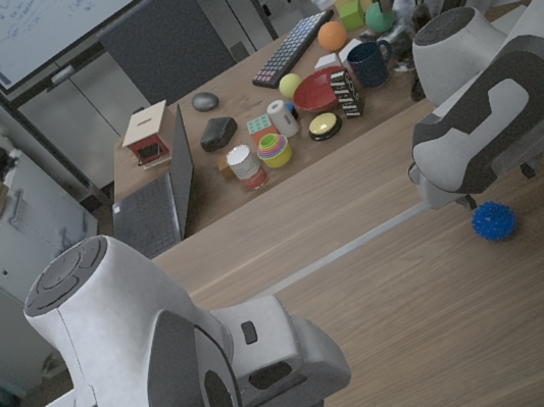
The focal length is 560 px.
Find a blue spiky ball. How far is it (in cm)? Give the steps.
Location: (493, 224)
Edges: (491, 239), (495, 203)
Apparent size = sqrt((495 - 491)^2 + (239 - 203)^2) = 36 px
Real size: about 5.7 cm
Distance from the camera = focal length * real size / apparent size = 560 * 5.7 / 36 = 88.7 cm
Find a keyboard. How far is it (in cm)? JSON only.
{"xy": [277, 67], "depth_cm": 164.4}
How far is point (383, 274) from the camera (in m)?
0.957
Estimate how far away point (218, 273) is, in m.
1.175
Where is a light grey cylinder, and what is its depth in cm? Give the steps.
Location: (290, 129)
Edges: (272, 102), (293, 135)
Apparent size = sqrt((293 - 272)^2 + (135 - 102)^2) = 39 px
Real size: about 10.1 cm
Distance from the camera = focal length * real size / apparent size = 560 * 10.1 / 39 = 145.0 cm
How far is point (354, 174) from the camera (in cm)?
114.8
